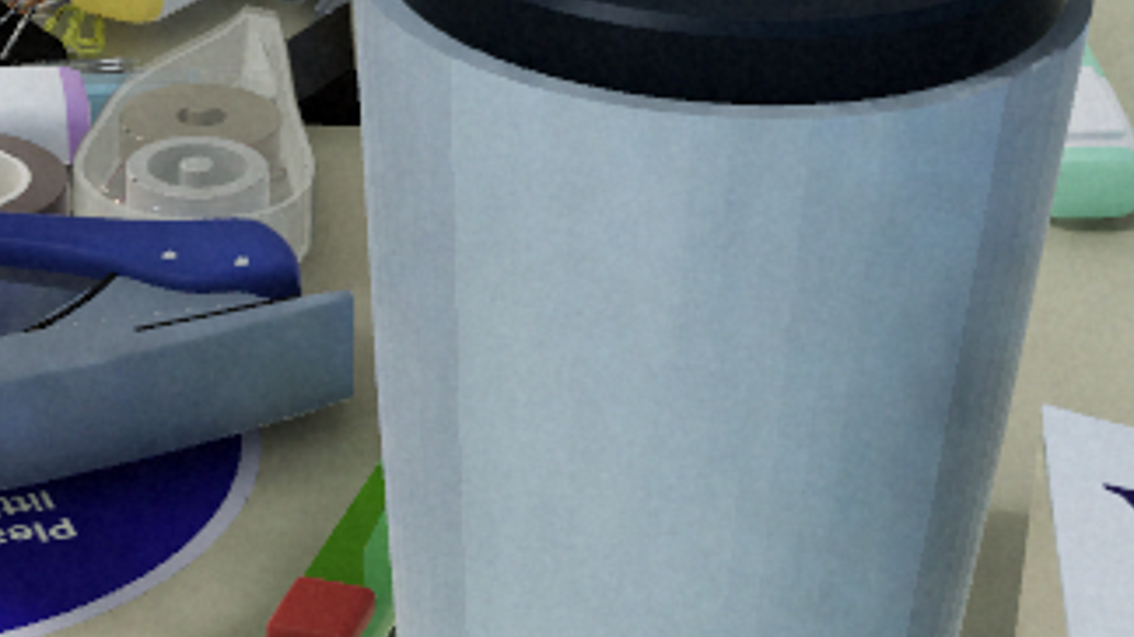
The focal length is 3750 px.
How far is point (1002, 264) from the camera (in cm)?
45.2
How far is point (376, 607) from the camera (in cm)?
54.8
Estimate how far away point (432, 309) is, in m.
0.456
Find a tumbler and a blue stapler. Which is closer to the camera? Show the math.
Tumbler: at (743, 362), depth ≈ 43.9 cm
Blue stapler: at (40, 407), depth ≈ 58.5 cm
Comparison: 43.9 < 58.5
Closer: tumbler
